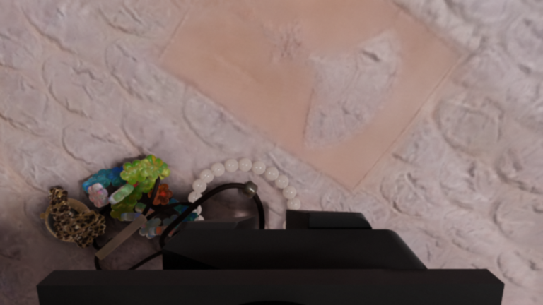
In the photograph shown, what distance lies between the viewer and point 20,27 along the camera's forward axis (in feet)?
0.54

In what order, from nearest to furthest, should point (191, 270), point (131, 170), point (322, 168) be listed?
1. point (191, 270)
2. point (131, 170)
3. point (322, 168)

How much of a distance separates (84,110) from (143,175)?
53mm

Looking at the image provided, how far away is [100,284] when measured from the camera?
69 mm

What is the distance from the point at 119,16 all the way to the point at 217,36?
51mm

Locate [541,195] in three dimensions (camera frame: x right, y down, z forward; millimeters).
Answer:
(165, 27, 192)

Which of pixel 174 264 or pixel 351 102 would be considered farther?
pixel 351 102

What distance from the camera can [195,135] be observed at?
7.08 inches

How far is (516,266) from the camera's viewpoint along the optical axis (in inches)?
8.09

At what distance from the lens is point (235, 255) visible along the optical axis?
8.7 cm

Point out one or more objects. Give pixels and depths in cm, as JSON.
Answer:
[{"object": "brown cord accessory", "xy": [141, 220], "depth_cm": 16.7}, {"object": "gold wristwatch", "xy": [72, 223], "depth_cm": 17.3}, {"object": "white bead bracelet", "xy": [271, 171], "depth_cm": 17.8}, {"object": "colourful flower bead bracelet", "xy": [140, 177], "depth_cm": 16.5}]

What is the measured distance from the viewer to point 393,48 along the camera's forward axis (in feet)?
0.55

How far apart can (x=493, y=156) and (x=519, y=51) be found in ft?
0.19

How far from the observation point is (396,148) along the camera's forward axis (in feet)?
0.60

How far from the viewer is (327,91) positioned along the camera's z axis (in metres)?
0.17

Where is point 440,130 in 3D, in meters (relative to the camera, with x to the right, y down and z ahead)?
(0.097, -0.013, 0.181)

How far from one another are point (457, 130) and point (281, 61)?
108 millimetres

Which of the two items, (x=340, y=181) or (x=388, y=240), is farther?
(x=340, y=181)
